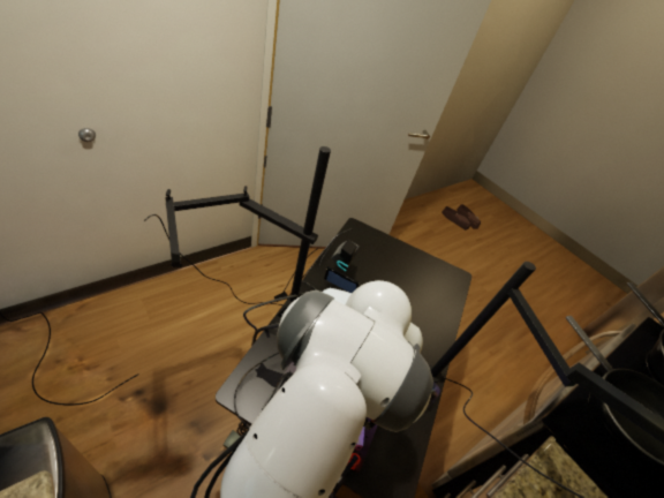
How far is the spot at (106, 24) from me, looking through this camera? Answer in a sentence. Looking through the camera, the spot at (106, 24) is about 1.20 m away.
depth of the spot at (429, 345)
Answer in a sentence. The range from the camera to the spot at (429, 345) is 1.30 m.
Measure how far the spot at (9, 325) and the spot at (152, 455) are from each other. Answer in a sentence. The segment joining the spot at (9, 325) and the spot at (152, 455) has a length of 1.01 m.
